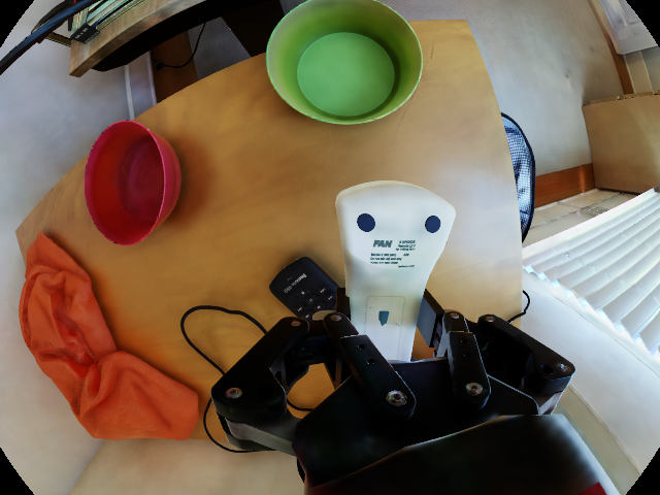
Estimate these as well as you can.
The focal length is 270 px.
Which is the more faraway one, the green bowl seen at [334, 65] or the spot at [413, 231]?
The green bowl seen at [334, 65]
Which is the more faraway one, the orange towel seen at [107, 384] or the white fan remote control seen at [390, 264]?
The orange towel
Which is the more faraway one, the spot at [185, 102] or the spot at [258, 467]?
The spot at [258, 467]
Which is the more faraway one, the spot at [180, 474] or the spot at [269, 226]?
The spot at [180, 474]
